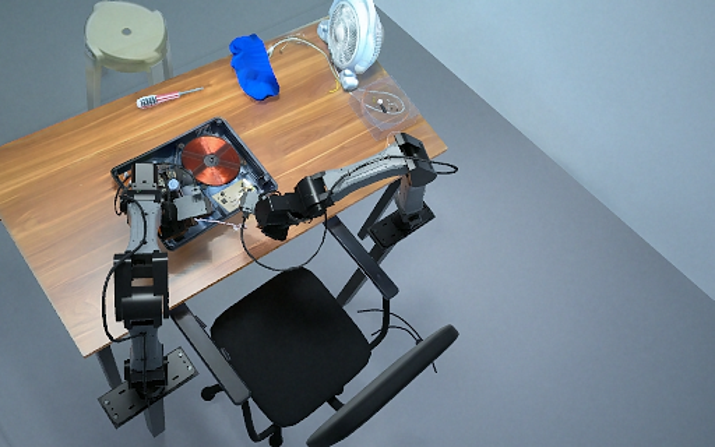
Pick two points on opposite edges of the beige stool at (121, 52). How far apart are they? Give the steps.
Real span ≈ 28.7 cm
Edges: (85, 57), (170, 46)
Span in pixels = √((170 - 85)² + (57 - 46)²) = 86 px
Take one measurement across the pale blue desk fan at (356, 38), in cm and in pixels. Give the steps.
Real span ≈ 18.1 cm
Edges: (329, 50), (383, 28)
Span in pixels = √((383 - 329)² + (50 - 28)²) = 58 px
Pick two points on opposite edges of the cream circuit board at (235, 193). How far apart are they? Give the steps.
Real span ≈ 10.7 cm
Edges: (220, 204), (252, 183)
Span in pixels = √((252 - 220)² + (204 - 183)²) = 38 px
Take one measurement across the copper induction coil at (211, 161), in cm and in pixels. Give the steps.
Real span ≈ 15.4 cm
Edges: (192, 139), (230, 182)
Span in pixels = √((230 - 192)² + (182 - 139)²) = 57 px
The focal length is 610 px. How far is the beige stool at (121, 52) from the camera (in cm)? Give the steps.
Depth = focal length · real span / span in pixels = 610 · 28.7 / 86 = 203.6 cm
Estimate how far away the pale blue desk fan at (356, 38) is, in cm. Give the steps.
Depth = focal length · real span / span in pixels = 610 · 18.1 / 58 = 190.4 cm
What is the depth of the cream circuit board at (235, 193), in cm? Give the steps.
Depth = focal length · real span / span in pixels = 610 · 10.7 / 38 = 171.8 cm
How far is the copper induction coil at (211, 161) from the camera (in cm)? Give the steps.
Depth = focal length · real span / span in pixels = 610 · 15.4 / 57 = 164.8 cm
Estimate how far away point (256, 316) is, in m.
1.82
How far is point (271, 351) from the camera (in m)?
1.79
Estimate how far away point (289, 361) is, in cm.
179.2
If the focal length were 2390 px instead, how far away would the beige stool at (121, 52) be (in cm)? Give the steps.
Depth = focal length · real span / span in pixels = 2390 · 28.7 / 86 = 797.6 cm
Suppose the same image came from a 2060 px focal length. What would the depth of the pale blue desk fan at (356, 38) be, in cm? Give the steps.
Depth = focal length · real span / span in pixels = 2060 · 18.1 / 58 = 642.9 cm
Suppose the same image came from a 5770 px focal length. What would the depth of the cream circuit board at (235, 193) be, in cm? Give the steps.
Depth = focal length · real span / span in pixels = 5770 · 10.7 / 38 = 1624.7 cm
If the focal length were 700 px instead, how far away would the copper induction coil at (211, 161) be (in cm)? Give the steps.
Depth = focal length · real span / span in pixels = 700 · 15.4 / 57 = 189.1 cm
